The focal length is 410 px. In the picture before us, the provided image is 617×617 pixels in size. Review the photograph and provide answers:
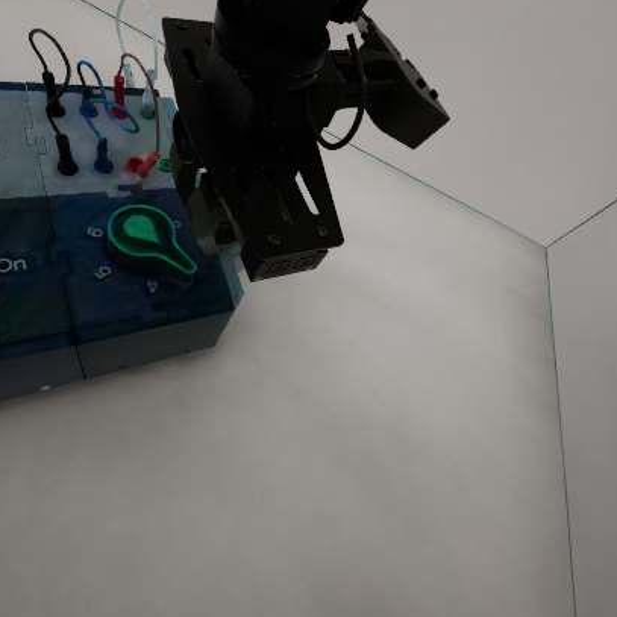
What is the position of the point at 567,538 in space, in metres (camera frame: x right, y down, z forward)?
(0.242, 0.213, 0.415)

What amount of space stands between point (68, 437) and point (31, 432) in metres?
0.024

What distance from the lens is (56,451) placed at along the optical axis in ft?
0.915

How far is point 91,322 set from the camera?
0.244m

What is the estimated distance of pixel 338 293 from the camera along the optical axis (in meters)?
0.431

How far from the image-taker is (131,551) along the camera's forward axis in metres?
0.274

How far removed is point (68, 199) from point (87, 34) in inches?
12.49

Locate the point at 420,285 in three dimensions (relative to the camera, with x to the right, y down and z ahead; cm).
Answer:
(12.8, -3.1, 48.3)

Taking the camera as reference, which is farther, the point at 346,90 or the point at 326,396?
the point at 326,396

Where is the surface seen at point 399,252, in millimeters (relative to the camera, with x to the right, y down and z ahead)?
(107, -71, 493)

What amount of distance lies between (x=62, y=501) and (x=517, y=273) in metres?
0.558

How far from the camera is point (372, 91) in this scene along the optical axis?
0.191 m

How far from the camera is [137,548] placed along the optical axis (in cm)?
27.6

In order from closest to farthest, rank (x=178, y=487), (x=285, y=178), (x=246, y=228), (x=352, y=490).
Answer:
1. (x=246, y=228)
2. (x=285, y=178)
3. (x=178, y=487)
4. (x=352, y=490)

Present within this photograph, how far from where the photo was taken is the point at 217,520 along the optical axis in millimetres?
302

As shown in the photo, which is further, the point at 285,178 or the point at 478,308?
the point at 478,308

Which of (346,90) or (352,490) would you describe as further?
(352,490)

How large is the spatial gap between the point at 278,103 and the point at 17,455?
27.7 centimetres

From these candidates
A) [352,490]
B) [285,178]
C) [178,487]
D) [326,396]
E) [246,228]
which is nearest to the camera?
[246,228]

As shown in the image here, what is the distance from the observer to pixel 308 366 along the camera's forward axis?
1.253 ft

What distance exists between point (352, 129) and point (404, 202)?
0.386 meters

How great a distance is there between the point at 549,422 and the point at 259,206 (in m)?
0.441

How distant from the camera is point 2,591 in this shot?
0.794 feet
